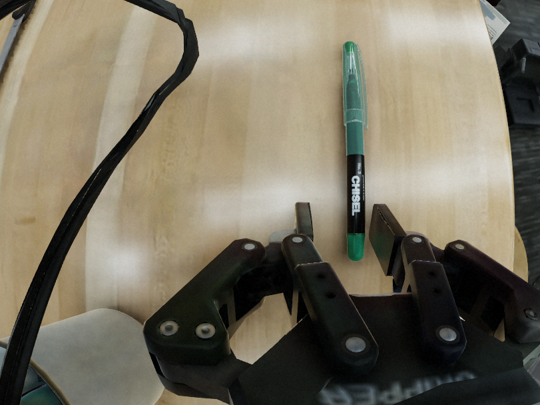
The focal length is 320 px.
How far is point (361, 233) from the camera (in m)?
0.165
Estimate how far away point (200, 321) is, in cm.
7.8
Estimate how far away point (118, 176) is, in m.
0.183
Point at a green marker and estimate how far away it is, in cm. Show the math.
Location: (353, 206)
Edge pixels: (355, 122), (356, 261)
Span in the image = √((356 - 355)² + (261 - 122)²) = 139 px
Physical span ≈ 7.7 cm
Depth = focal length · physical span / span in the image = 320 · 7.7 / 139 = 17.7 cm
